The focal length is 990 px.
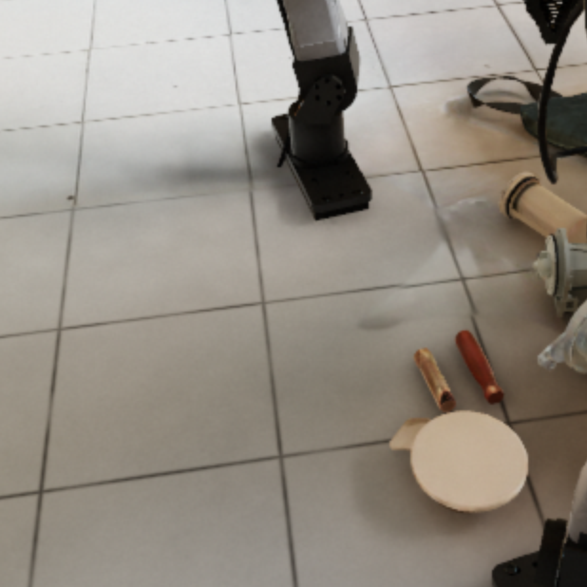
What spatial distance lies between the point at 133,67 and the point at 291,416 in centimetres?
70.3

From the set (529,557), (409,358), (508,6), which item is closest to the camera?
(529,557)

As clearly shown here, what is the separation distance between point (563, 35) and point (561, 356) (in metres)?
0.32

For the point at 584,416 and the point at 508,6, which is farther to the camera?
the point at 508,6

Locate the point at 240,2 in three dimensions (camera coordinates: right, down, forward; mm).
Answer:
(-80, -447, 1541)

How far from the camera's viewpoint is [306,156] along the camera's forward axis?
113.2 cm

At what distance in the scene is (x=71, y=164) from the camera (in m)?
1.23

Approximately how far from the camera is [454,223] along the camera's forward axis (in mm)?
1084

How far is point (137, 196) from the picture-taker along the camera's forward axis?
1.17m

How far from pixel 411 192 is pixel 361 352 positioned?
10.41 inches

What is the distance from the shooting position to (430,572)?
0.76m

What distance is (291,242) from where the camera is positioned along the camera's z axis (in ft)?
3.55

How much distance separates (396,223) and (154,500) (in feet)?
1.39

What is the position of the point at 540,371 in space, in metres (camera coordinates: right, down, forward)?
(0.230, 0.073, 0.905)

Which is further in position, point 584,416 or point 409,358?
point 409,358

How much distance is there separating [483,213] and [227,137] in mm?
351

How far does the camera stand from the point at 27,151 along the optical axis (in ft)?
4.15

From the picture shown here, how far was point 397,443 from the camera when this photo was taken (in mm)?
817

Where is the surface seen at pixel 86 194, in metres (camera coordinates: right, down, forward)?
(-0.239, -0.115, 1.182)

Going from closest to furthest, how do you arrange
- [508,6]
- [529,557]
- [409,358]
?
[529,557] < [409,358] < [508,6]

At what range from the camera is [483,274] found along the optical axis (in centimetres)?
101.5

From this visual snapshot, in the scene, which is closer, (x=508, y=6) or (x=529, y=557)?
(x=529, y=557)

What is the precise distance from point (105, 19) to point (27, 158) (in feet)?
1.22
